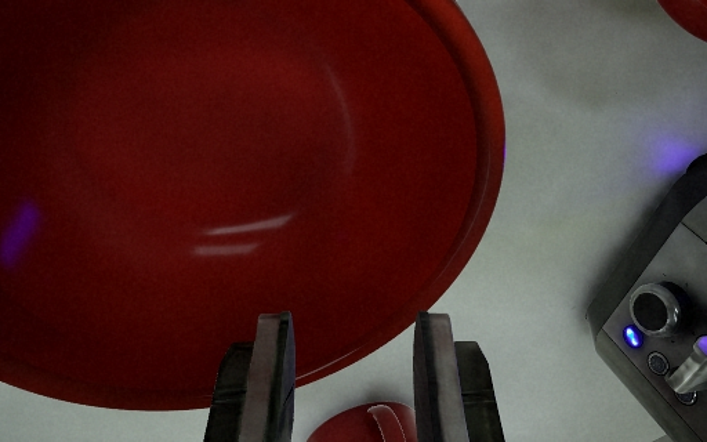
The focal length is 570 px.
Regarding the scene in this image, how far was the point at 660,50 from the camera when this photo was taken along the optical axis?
0.24 meters

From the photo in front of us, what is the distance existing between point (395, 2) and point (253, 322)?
0.430 ft

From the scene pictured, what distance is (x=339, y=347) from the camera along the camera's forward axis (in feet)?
0.67

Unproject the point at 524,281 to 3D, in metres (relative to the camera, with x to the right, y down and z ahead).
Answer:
(0.096, 0.034, 0.318)

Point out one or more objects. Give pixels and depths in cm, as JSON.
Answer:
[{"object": "red bowl", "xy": [18, 319], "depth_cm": 17.0}]

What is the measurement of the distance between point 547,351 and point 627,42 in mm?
220

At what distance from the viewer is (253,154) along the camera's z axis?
204 mm

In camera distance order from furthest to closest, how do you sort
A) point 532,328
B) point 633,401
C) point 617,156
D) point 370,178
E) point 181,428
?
1. point 633,401
2. point 532,328
3. point 181,428
4. point 617,156
5. point 370,178

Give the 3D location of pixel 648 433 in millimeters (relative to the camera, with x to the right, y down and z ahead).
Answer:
(284, 204, 545)

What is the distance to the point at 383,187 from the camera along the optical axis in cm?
20.5

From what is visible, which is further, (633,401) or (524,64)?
(633,401)

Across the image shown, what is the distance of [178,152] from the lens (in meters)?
0.20

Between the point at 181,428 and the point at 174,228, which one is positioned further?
the point at 181,428

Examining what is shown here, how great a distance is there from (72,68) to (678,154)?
0.897ft

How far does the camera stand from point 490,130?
152mm

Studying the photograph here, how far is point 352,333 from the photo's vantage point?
0.20 meters

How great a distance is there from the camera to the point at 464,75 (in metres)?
0.14

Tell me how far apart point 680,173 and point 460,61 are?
0.21 m
